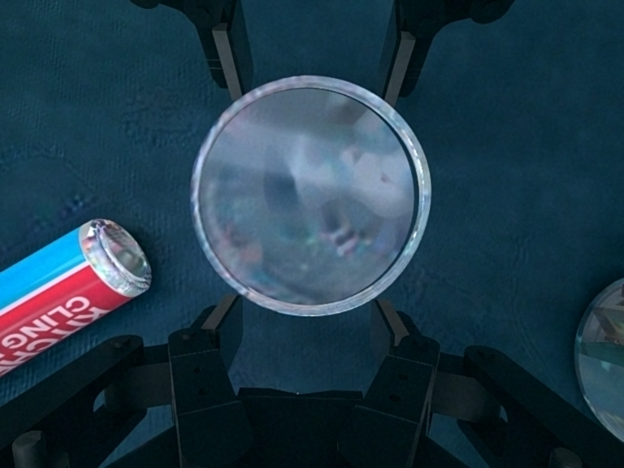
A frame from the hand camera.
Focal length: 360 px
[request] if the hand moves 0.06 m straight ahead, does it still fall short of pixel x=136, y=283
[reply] No
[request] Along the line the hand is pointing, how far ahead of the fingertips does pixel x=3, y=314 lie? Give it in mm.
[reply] 7 mm.
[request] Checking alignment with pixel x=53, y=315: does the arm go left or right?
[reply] For pixel x=53, y=315, it's left.
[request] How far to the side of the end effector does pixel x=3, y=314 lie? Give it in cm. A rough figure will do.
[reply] 14 cm to the left, approximately.
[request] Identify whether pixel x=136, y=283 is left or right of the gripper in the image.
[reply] Easy: left.
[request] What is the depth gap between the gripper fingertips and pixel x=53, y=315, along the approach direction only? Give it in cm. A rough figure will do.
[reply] Something like 1 cm.
